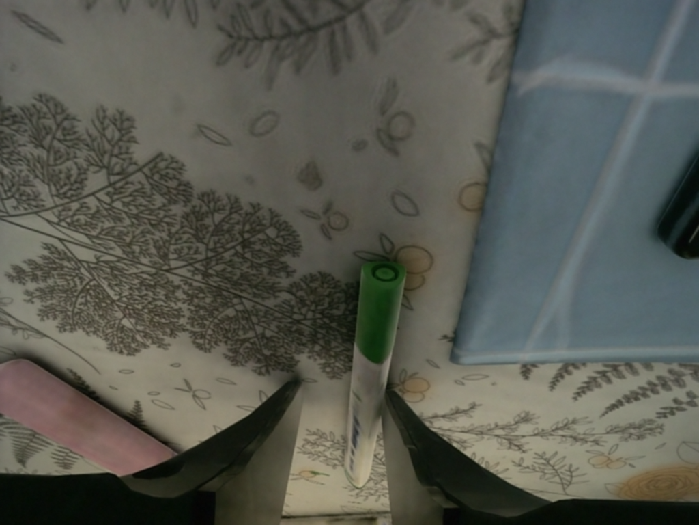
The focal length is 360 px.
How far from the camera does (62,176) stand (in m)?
0.09

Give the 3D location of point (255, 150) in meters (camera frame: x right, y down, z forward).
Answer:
(-0.022, -0.026, 0.085)

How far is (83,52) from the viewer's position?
0.243 feet

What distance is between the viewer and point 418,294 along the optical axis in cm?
11.1

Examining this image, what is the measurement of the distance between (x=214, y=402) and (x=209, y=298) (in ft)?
0.20

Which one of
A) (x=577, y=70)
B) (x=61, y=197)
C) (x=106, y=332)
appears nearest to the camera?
(x=577, y=70)

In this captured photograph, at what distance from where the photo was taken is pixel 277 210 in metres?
0.10

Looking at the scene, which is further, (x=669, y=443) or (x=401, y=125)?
(x=669, y=443)

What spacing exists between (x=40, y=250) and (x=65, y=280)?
0.01m

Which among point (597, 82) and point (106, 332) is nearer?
point (597, 82)

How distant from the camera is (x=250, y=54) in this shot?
0.07 metres

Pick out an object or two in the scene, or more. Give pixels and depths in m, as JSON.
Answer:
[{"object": "green pen cap", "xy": [387, 289], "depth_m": 0.093}, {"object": "white pen", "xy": [362, 439], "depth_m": 0.140}, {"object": "pink highlighter pen", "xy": [22, 388], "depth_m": 0.128}]

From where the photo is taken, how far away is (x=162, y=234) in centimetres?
10.1

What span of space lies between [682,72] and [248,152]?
0.09 meters

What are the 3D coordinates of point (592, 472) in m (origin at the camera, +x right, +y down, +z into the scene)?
(0.118, 0.102, 0.177)

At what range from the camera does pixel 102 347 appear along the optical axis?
13.2 centimetres

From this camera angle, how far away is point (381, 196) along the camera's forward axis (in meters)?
0.09
